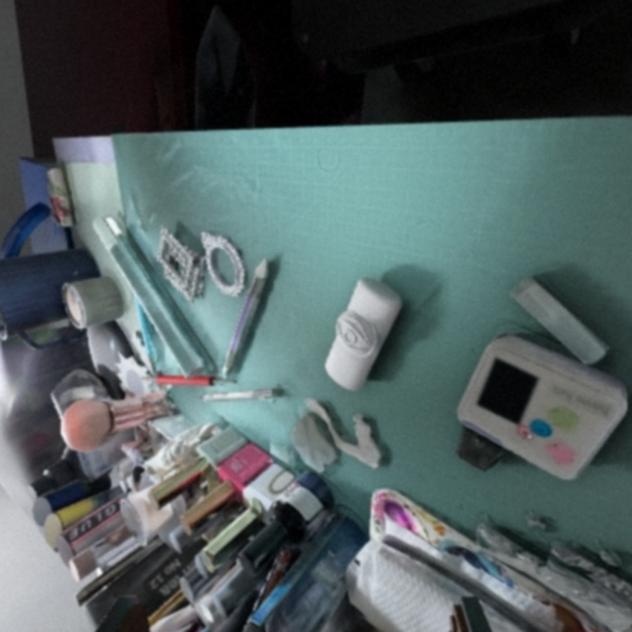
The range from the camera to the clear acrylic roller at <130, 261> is 35 cm.
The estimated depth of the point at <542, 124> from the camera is 12 cm.
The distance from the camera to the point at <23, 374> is 55 cm.
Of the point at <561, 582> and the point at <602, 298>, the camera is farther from the point at <561, 582>.
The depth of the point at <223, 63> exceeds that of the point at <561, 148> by 32 cm.
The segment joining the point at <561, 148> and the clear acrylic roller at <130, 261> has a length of 36 cm.
